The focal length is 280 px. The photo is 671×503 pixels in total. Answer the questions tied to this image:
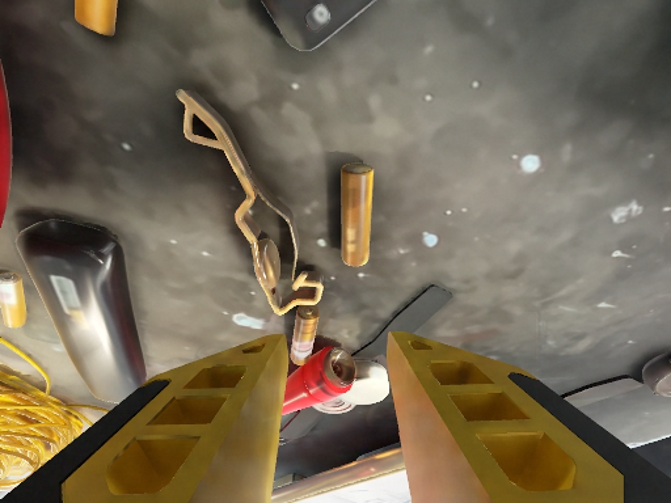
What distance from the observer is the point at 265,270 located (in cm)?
13.4

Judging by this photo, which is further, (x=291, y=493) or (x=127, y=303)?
(x=291, y=493)

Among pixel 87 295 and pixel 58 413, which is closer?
pixel 87 295

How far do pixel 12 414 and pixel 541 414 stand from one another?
1.196ft

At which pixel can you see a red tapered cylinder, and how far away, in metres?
[313, 379], 0.185 metres

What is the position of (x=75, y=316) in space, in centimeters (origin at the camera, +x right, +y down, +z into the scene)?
(-15.0, 3.7, 16.3)

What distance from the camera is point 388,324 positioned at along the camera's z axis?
189 mm

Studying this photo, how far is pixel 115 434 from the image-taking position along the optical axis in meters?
0.048

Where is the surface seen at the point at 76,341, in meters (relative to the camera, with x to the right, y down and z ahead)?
(-0.163, 0.057, 0.179)

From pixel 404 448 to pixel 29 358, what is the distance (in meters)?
0.290

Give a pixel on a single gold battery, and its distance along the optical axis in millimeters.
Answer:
(355, 252), 139 millimeters

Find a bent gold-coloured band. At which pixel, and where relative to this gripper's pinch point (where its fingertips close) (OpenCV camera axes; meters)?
[268,260], offset (-0.033, -0.027, 0.043)

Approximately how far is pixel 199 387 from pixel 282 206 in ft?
0.289

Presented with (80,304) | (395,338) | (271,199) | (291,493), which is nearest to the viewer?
(395,338)

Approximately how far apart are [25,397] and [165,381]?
0.287 meters

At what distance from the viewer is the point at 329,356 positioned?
0.612 ft

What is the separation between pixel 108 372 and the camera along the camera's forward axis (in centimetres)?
20.3

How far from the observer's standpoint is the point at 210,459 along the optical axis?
4.2cm

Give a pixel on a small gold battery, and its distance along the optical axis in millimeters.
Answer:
(17, 312), 180 millimeters

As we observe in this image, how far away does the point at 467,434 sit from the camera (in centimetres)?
4.6

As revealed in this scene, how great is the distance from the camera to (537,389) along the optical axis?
0.057 m
